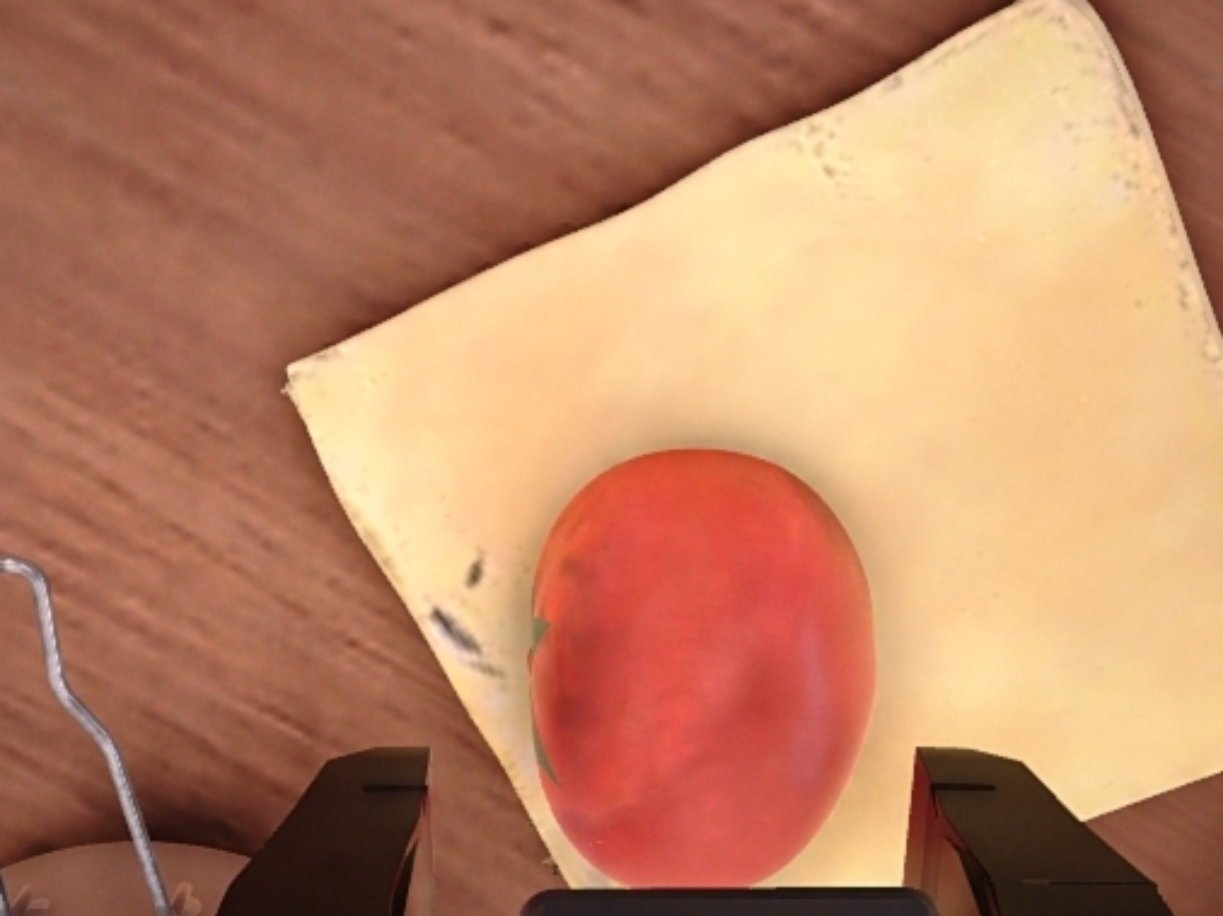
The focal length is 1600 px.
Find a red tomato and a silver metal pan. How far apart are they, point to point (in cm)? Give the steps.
Red tomato: pixel (661, 680), depth ≈ 18.1 cm
Silver metal pan: pixel (158, 890), depth ≈ 19.8 cm
Difference in the image plane ≈ 6.8 cm
Depth difference = 19.8 − 18.1 = 1.7 cm
Distance = √(difference in the image plane² + depth difference²) = √(6.8² + 1.7²) = 7.0 cm
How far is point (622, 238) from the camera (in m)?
0.190
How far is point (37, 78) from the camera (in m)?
0.191
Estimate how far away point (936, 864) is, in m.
0.160
